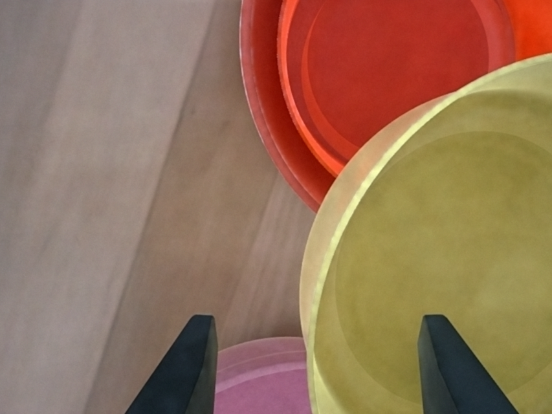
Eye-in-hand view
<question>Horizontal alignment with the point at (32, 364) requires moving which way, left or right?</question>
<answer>left</answer>
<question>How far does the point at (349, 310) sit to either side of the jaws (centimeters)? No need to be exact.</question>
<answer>right 1 centimeter</answer>
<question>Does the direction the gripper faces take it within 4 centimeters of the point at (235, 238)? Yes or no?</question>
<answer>no</answer>
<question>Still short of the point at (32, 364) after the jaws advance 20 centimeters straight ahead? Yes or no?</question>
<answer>no</answer>
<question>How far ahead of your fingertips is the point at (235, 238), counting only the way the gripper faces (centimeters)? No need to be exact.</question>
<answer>12 centimeters</answer>
